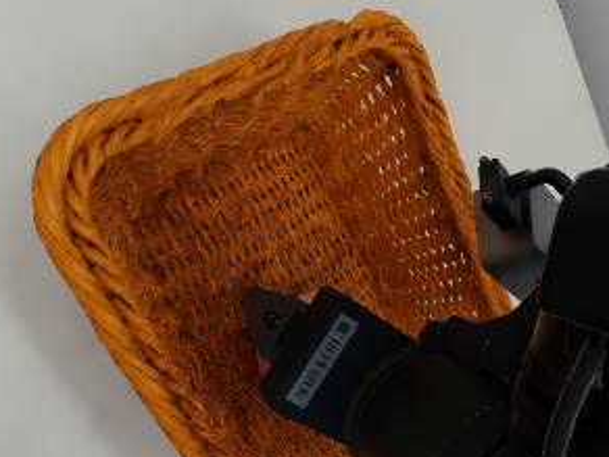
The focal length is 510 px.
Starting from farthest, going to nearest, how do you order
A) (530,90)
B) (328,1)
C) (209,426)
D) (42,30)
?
(530,90) > (328,1) > (42,30) > (209,426)

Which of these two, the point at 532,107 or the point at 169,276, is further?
the point at 532,107

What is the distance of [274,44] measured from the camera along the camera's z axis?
0.217 metres

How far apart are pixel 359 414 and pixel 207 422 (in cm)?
6.0

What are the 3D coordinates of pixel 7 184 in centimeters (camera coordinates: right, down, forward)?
(-13.5, -1.8, 23.6)

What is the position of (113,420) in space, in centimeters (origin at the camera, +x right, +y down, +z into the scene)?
(-9.7, 9.9, 25.0)

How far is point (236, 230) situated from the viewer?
0.279 m

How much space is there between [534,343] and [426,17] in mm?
329

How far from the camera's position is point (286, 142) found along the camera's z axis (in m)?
0.302

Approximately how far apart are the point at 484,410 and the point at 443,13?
1.120 feet

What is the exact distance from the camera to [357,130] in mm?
292

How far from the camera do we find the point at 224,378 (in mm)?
268

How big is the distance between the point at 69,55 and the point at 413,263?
0.215m

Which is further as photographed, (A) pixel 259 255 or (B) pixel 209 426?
(A) pixel 259 255

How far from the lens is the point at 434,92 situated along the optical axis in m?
0.265

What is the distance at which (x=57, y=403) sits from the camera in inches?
9.35

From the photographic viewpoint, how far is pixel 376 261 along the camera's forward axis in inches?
12.77
